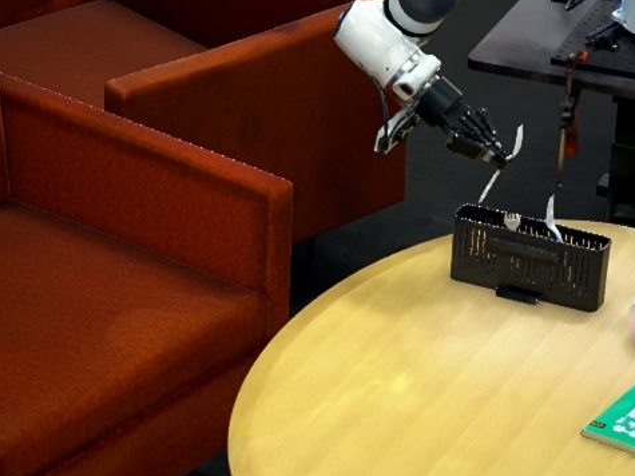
### Would you say the spot at (241, 35) or the orange-red armchair @ (75, 293) is farther from the camera?
spot at (241, 35)

### Would you say the spot at (167, 52) or the spot at (147, 187) is farther from the camera?
spot at (167, 52)

### Estimate the camera's range to the spot at (251, 354). In m, please. Digits only.
4.58

### Where along the depth axis is the black container @ (538, 260), counting from the camera? In m, please. Digits only.
4.29

### Roughly how far is the spot at (241, 35) from the orange-red armchair @ (75, 293) in the actual scene? In m, please. Digits only.
1.10

